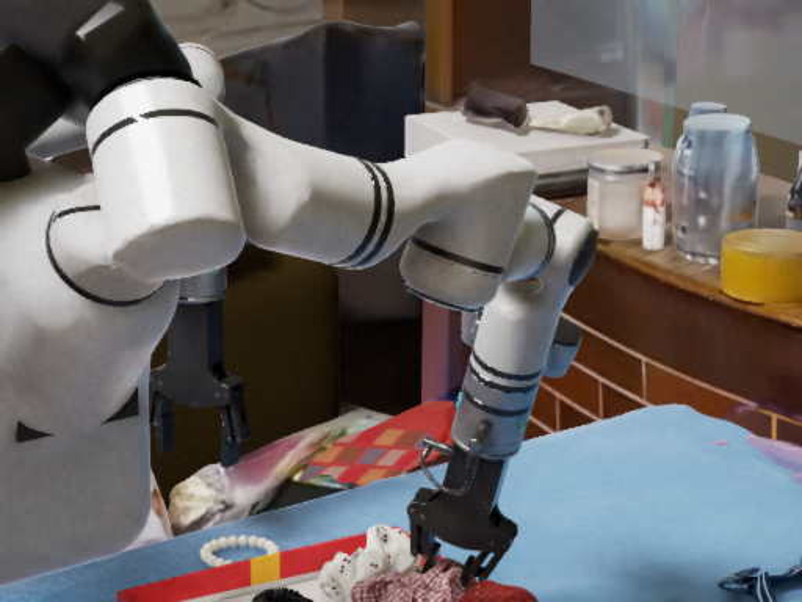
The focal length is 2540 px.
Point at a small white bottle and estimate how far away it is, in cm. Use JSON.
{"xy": [657, 234], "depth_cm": 280.8}
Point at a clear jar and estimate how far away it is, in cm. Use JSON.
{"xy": [715, 140], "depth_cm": 272.4}
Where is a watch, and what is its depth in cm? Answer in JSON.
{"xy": [746, 583], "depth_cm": 216.4}
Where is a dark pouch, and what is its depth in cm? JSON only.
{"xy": [481, 101], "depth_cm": 313.5}
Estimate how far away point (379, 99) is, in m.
3.270
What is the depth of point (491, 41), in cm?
321.8
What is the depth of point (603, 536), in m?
2.284
